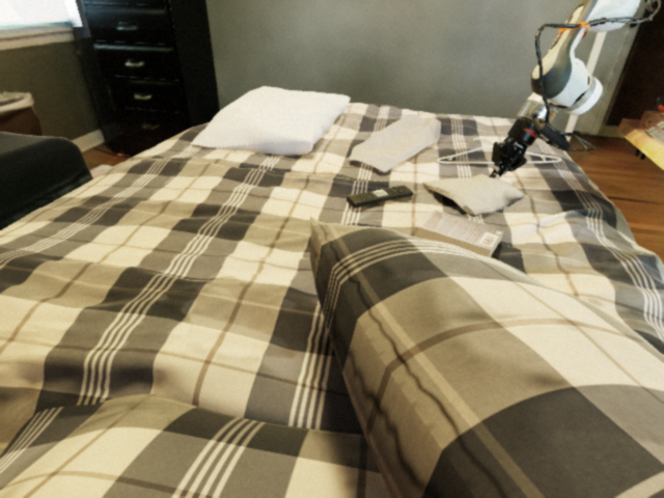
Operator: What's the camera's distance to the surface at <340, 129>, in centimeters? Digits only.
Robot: 159.4
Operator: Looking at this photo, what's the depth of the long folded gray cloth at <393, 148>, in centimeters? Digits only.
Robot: 141.2
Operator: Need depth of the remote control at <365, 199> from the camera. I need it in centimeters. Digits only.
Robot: 107.0
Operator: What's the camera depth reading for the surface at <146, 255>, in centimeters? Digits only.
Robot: 81.7
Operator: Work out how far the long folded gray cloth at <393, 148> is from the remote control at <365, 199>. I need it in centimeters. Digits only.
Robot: 42.7
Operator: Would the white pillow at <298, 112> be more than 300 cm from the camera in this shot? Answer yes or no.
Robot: No.
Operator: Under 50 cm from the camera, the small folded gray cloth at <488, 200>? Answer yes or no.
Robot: No.
